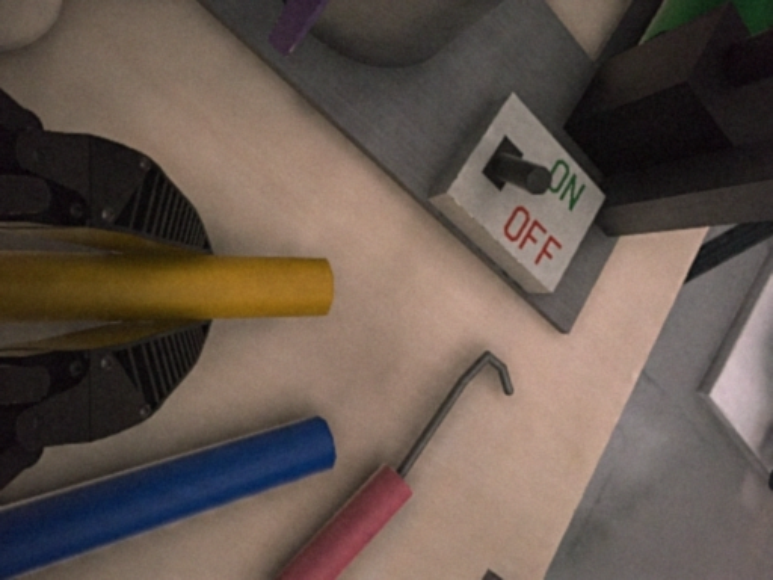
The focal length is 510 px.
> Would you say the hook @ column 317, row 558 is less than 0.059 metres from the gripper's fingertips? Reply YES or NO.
NO
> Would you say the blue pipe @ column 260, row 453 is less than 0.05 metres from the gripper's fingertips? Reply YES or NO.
NO
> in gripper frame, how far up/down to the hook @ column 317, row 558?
0.114 metres down
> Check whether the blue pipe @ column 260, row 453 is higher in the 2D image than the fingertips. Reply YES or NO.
NO
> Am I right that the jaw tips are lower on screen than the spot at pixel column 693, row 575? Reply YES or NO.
NO
